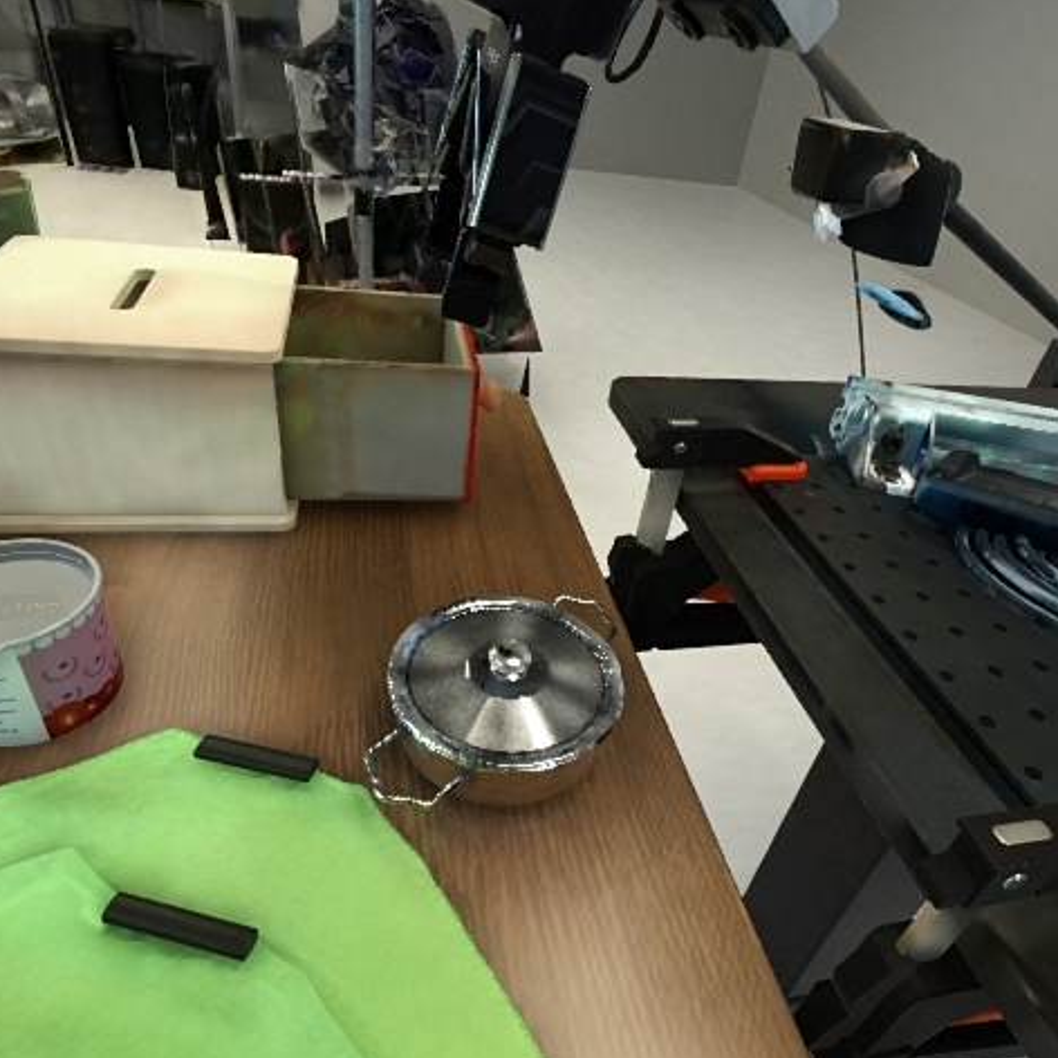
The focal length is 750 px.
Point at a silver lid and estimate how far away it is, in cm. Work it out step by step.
Position in the image: (534, 666)
Endpoints: (387, 682), (623, 682)
Size in pixels = 623 − 387 = 236 px
Real size ≈ 9.7 cm
Distance = focal length × real size / size in pixels = 750 × 9.7 / 236 = 30.8 cm
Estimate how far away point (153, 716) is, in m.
0.315
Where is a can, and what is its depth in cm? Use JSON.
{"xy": [63, 693], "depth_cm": 29.2}
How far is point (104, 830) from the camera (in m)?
0.270
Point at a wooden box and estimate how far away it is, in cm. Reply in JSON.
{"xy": [95, 335], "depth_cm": 34.8}
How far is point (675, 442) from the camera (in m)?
0.416
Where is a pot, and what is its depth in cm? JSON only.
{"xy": [536, 785], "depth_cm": 29.5}
